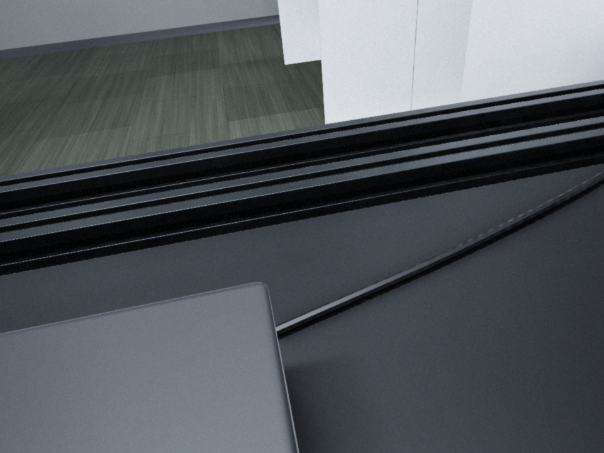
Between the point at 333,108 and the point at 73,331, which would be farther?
the point at 333,108

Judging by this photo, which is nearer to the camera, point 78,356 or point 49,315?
point 78,356

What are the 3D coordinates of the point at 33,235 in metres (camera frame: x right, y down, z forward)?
(-0.183, 0.006, 0.306)

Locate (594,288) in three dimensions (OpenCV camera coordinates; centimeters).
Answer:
(17.2, 3.6, 25.3)

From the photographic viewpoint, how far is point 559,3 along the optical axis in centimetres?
65.6

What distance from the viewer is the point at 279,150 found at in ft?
1.252

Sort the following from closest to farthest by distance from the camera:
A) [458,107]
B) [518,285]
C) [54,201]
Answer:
[518,285] → [54,201] → [458,107]

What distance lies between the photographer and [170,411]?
0.141 m

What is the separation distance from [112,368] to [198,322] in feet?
0.107

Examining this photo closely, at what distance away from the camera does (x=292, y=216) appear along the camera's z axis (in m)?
0.336

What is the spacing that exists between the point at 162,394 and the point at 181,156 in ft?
0.905

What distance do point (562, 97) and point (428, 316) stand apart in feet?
0.960

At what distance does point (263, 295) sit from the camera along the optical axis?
0.178m

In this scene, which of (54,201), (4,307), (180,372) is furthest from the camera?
(54,201)

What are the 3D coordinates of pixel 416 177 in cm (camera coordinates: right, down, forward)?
(8.8, -3.8, 33.6)

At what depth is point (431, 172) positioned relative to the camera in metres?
0.336

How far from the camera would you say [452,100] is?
79.07 inches

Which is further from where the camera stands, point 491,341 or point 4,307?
point 4,307

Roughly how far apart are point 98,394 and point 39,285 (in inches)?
7.38

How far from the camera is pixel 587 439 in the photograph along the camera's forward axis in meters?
0.187

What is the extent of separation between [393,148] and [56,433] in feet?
1.103

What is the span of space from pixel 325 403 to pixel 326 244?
120 millimetres

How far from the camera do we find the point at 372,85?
1.895 metres
